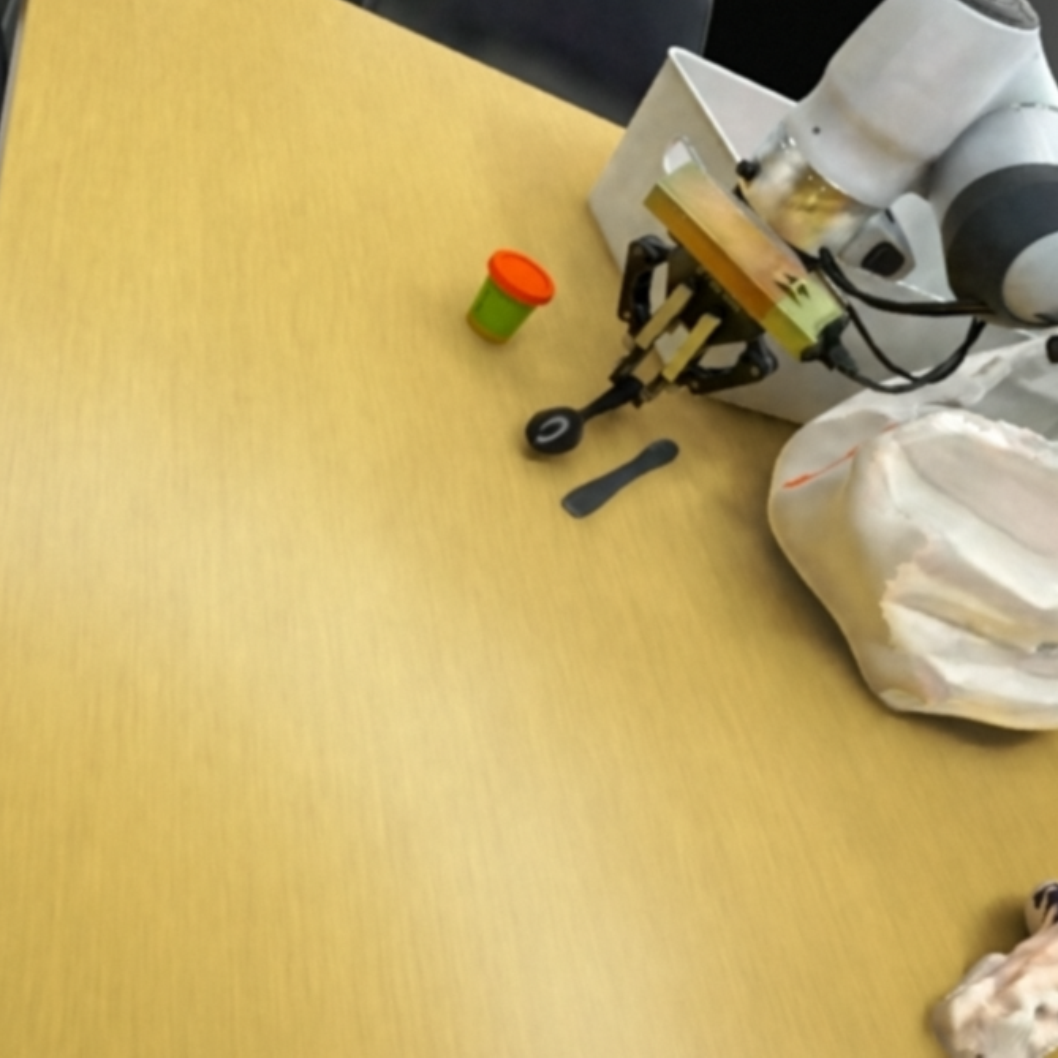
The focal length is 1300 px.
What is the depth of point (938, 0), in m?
0.724
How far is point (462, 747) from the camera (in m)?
0.647
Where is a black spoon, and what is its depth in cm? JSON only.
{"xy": [546, 430], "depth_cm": 84.8}
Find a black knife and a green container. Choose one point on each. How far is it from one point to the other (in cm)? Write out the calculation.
Black knife: pixel (590, 497), depth ≈ 85.9 cm
Green container: pixel (513, 301), depth ≈ 91.1 cm
Difference across the image ≈ 14.5 cm
Depth difference = 91.1 - 85.9 = 5.2 cm
Total distance = √(difference across the image² + depth difference²) = √(14.5² + 5.2²) = 15.4 cm
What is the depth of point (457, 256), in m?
1.003
